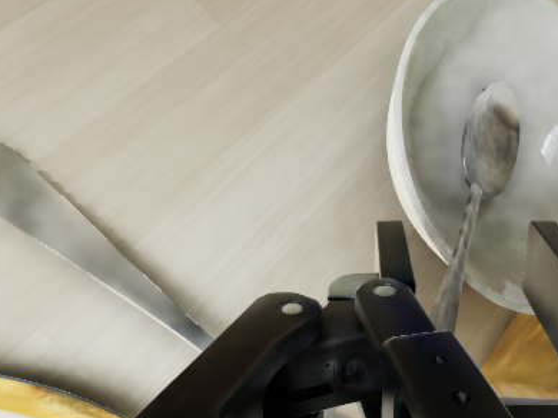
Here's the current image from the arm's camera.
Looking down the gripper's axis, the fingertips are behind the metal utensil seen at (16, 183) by 0.040 metres.
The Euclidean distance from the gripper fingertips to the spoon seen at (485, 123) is 0.143 metres.
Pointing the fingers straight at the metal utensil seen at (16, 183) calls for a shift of 0.139 metres left and 0.008 metres up.
